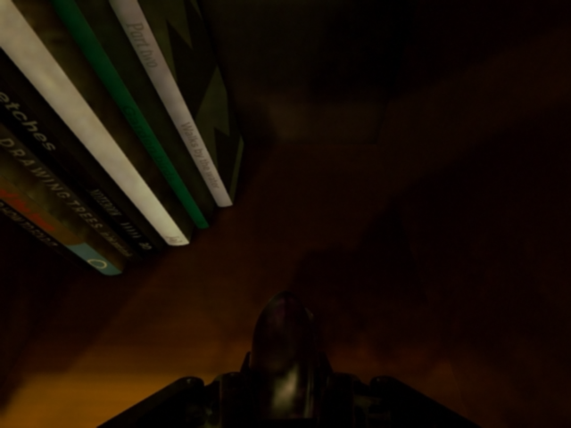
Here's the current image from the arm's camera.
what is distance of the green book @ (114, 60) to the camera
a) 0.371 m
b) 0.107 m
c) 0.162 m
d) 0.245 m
c
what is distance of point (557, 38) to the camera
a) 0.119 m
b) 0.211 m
a
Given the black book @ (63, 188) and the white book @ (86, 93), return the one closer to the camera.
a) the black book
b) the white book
b
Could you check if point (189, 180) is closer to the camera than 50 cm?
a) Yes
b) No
a
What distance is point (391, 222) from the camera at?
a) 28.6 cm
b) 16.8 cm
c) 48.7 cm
a
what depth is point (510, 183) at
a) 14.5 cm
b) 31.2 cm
a
